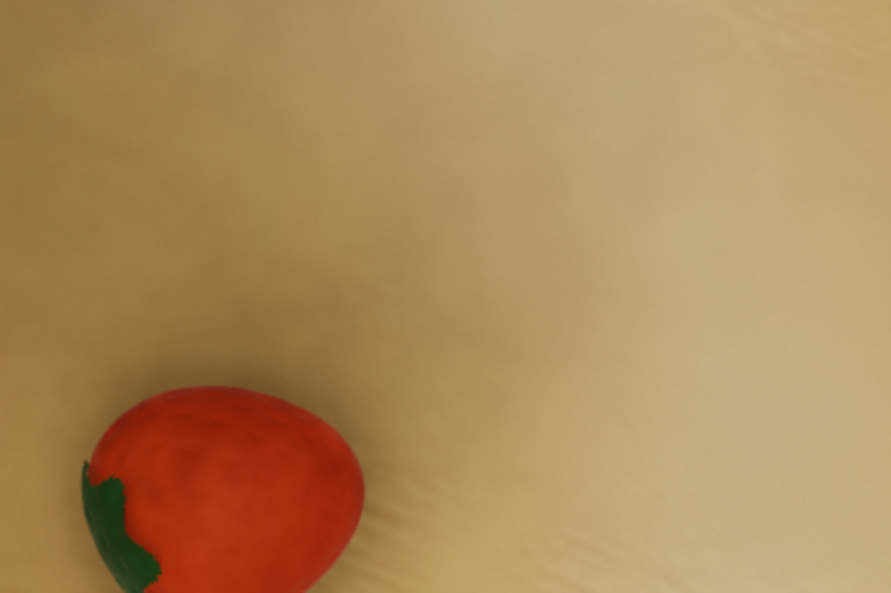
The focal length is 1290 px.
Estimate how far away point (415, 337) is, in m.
0.260
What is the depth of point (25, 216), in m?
0.256
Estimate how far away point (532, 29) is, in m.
0.260
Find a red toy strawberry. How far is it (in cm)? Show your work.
Pixel: (267, 499)
Opposite edges: (128, 410), (307, 589)
Span in the image = √((307 − 128)² + (589 − 410)²) = 253 px
Real span ≈ 4.4 cm
Distance from the camera = focal length × real span ÷ span in the image = 1290 × 4.4 ÷ 253 = 22.4 cm
